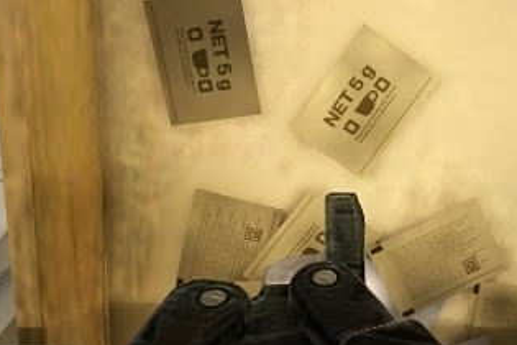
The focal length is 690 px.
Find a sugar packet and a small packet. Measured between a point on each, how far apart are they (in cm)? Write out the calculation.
Sugar packet: pixel (383, 102), depth ≈ 33.4 cm
Small packet: pixel (212, 239), depth ≈ 35.9 cm
Gap in the image plane ≈ 11.1 cm
Depth gap = 35.9 - 33.4 = 2.5 cm
Total distance = √(gap in the image plane² + depth gap²) = √(11.1² + 2.5²) = 11.4 cm
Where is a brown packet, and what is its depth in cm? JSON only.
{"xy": [498, 316], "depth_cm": 36.9}
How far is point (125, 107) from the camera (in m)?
0.34
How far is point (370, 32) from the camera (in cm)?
32.4
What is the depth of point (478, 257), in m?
0.36
